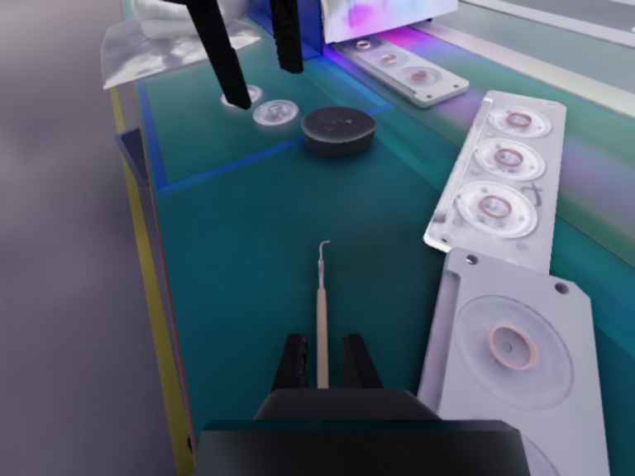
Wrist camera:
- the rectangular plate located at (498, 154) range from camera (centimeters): 19.9
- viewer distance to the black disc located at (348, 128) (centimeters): 21.0
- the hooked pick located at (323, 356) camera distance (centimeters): 12.6
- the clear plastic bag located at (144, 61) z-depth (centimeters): 38.4
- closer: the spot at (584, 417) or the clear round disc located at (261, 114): spot at (584, 417)
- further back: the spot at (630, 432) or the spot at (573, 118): spot at (573, 118)
